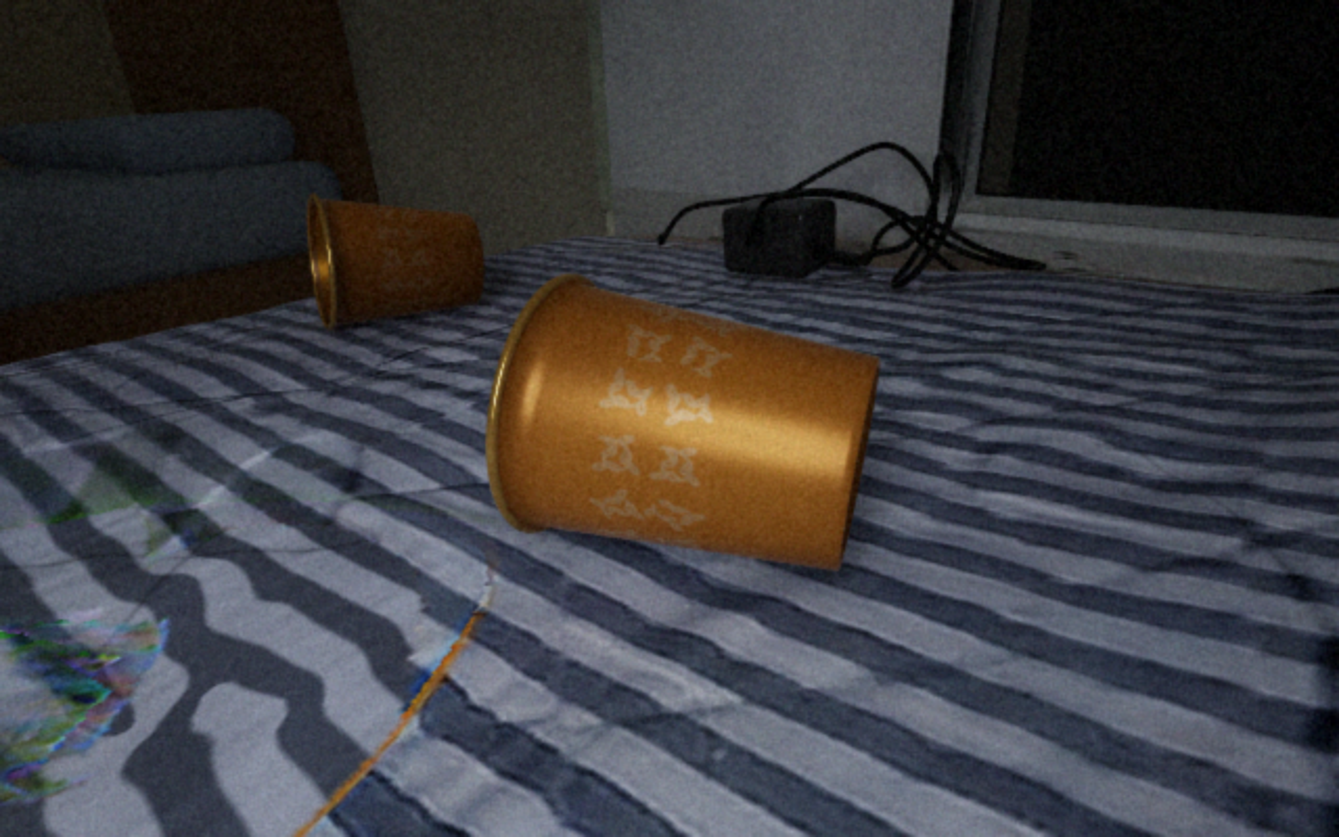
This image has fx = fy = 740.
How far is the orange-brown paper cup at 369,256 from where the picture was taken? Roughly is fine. 0.38 m
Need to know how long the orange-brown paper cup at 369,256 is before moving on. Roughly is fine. 0.10 m
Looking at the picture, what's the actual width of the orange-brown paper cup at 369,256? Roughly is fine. 0.06 m
